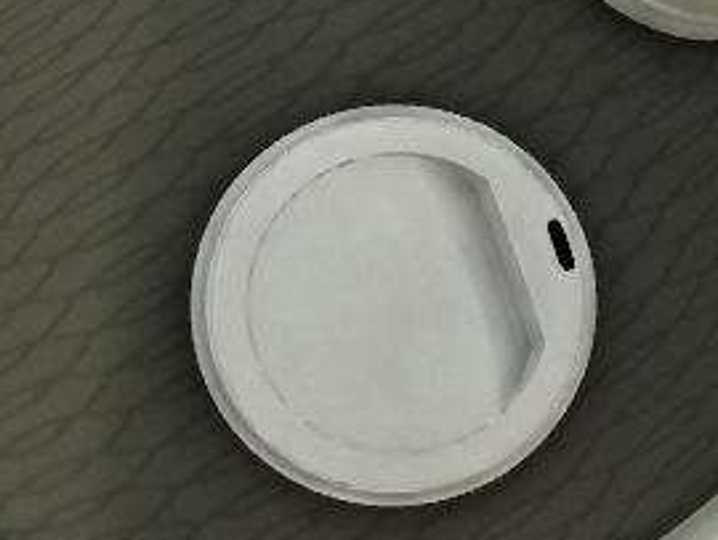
From the camera's viewpoint, the closer of point (527,75) and point (421,187) is point (421,187).
Measured from the camera, point (503,336) is 13 centimetres away.
As far as I can tell, point (49,450) is 14 centimetres from the camera.
The range from the camera to point (115,168) is 15 centimetres.
